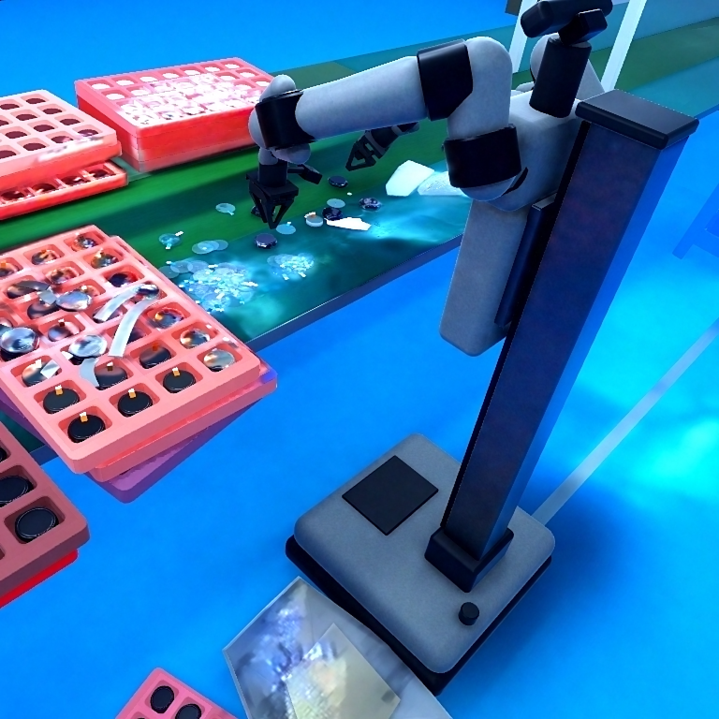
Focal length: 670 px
Operator: Which is nearer to us in this shot, the pink tray near (146,690) or the point at (359,504)?
Robot: The pink tray near (146,690)
Operator: What depth would a depth sensor at the camera report for the point at (227,81)? Round it. Don't use digits.
Robot: One hundred eighty-two centimetres
Operator: In this picture, how far from the camera is the point at (157,158)? Round it. Don't use digits.
Robot: One hundred sixty-two centimetres
Operator: Need the closer of the point at (524,254) and the point at (325,673) to the camera.
Robot: The point at (524,254)
